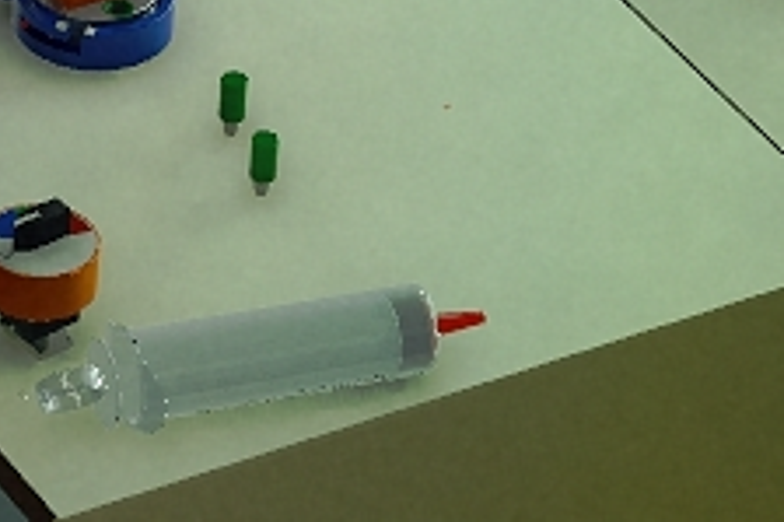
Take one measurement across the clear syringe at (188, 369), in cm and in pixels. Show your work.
Actual span ≈ 16.8 cm
Endpoints: (35, 390), (440, 337)
Apparent span = √((440 − 35)² + (390 − 337)²) = 408 px
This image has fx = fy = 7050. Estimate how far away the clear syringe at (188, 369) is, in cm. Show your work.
Distance = focal length × actual span ÷ apparent span = 7050 × 16.8 ÷ 408 = 290.3 cm
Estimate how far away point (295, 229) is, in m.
2.942
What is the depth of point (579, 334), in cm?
288.9
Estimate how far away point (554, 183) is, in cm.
297.3
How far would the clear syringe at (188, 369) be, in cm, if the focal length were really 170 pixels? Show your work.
Distance = focal length × actual span ÷ apparent span = 170 × 16.8 ÷ 408 = 7.0 cm
